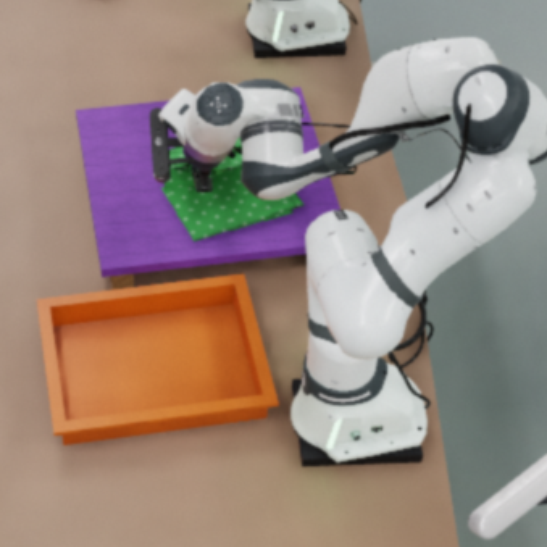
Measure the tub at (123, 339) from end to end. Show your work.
Real size ≈ 37.3 cm
Endpoints: (47, 372), (262, 344)
Size in pixels = √((262 − 47)² + (372 − 344)²) = 217 px
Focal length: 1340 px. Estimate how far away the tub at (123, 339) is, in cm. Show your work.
Depth = focal length × real size ÷ size in pixels = 1340 × 37.3 ÷ 217 = 230.3 cm
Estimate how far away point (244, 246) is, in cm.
242.1
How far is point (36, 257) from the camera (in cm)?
252.5
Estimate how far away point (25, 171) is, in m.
2.677
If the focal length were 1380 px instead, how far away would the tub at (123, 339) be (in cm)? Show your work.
Depth = focal length × real size ÷ size in pixels = 1380 × 37.3 ÷ 217 = 237.2 cm
